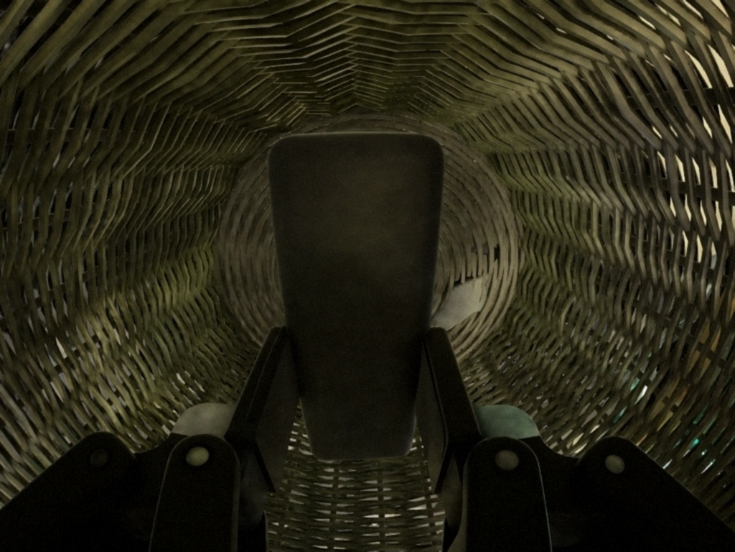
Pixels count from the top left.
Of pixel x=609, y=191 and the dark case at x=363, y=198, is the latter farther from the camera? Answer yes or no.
No.
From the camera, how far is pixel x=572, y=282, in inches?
About 5.6 inches.
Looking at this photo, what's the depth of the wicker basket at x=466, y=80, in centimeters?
That's 8.8 centimeters.
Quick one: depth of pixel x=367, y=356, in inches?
Approximately 3.1 inches.
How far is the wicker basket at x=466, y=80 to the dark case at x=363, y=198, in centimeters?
It's about 6.2 centimeters.
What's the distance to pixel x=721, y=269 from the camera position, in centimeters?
Its depth is about 5.4 centimeters.
